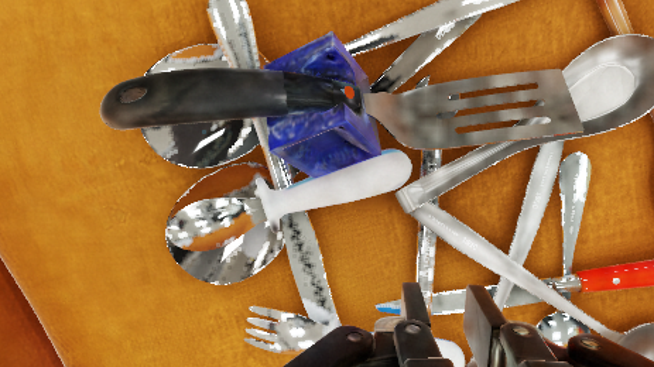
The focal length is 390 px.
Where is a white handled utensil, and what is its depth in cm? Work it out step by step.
Pixel: (199, 229)
Edge pixels: (166, 232), (412, 166)
Size in pixels = √((412 − 166)² + (232 − 166)²) = 255 px
True size ≈ 13.3 cm
Depth = focal length × true size / size in pixels = 390 × 13.3 / 255 = 20.3 cm
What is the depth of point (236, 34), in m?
0.194
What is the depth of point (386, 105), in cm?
20.3
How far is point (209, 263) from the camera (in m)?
0.236
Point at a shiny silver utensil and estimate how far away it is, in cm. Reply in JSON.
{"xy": [456, 10], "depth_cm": 20.0}
